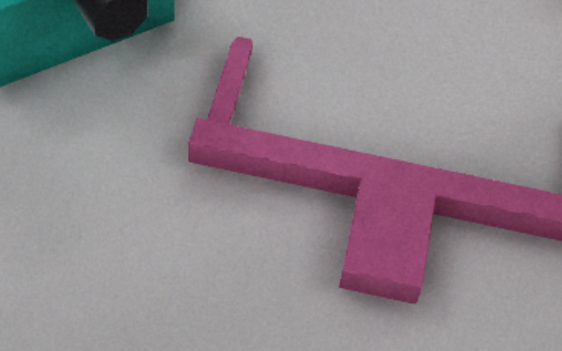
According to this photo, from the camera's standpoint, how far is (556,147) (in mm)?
329

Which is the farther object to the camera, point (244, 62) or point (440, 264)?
point (244, 62)

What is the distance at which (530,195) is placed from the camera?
0.305m

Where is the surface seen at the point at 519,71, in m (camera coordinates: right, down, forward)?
(0.079, -0.034, 0.346)

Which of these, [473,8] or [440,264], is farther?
[473,8]

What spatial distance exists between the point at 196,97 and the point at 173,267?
6.1 centimetres

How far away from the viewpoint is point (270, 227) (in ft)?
1.000

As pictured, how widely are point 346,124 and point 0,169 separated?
4.11 inches

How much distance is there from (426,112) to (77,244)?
11.6 cm

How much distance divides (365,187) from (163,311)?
6.7 centimetres

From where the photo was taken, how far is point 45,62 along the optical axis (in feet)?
1.078

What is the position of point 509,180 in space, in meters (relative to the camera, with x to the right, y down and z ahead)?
(0.069, 0.001, 0.321)

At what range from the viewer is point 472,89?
0.340m

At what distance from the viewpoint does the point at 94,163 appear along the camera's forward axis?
31.3 centimetres

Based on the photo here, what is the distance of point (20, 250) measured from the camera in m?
0.295

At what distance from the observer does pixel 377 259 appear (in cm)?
28.9
